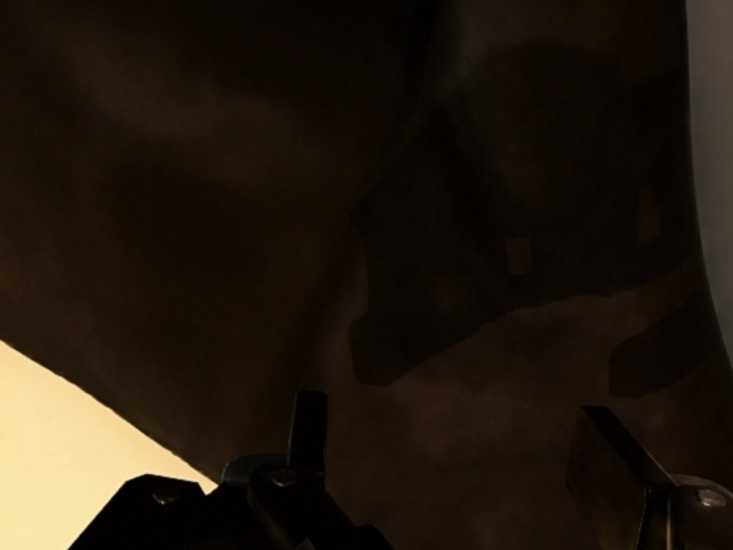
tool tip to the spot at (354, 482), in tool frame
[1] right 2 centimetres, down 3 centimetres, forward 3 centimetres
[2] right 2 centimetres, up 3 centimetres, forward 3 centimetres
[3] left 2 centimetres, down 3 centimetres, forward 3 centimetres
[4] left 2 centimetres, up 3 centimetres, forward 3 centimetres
[3] left 2 centimetres, down 3 centimetres, forward 3 centimetres
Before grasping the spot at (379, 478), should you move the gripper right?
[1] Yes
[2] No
[2] No
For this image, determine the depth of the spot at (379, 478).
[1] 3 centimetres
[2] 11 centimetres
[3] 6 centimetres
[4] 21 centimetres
[4] 21 centimetres
